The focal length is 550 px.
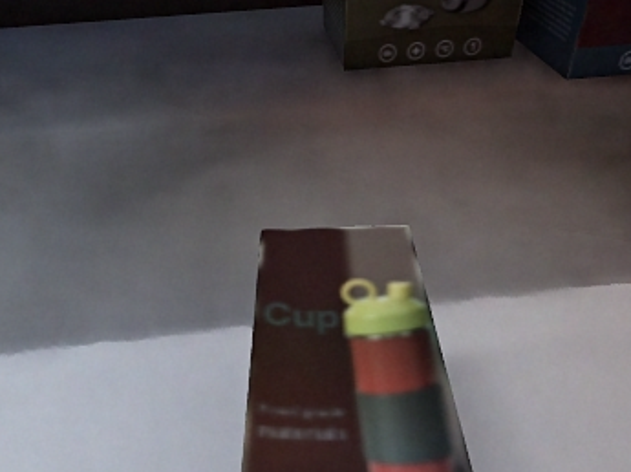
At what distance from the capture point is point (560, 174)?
340 mm

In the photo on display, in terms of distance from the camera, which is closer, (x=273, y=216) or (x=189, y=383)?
(x=189, y=383)

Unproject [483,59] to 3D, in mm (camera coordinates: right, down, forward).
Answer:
(147, -155, 482)

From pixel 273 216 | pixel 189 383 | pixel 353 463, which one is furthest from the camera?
pixel 273 216

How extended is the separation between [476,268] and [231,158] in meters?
0.18

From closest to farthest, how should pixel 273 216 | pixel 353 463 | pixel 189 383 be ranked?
pixel 353 463 < pixel 189 383 < pixel 273 216

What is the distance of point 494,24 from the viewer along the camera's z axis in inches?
18.27

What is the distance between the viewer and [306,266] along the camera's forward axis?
0.500 feet

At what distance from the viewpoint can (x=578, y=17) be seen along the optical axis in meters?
0.42

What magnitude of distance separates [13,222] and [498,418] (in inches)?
10.87

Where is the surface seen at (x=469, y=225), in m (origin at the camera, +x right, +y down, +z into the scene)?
(0.084, -0.006, 0.302)

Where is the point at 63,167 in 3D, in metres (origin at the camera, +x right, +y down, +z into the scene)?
(-0.168, -0.046, 0.358)

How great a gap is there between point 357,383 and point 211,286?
156mm

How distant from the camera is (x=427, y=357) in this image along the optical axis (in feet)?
0.42

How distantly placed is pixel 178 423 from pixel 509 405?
12.9 centimetres

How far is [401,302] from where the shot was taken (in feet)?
0.46

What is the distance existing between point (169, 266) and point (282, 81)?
0.772 ft

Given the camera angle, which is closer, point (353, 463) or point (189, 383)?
point (353, 463)

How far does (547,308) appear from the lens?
0.25 meters

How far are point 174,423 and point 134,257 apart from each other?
0.349 feet

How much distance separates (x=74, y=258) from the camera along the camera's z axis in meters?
0.29

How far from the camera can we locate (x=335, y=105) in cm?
42.1
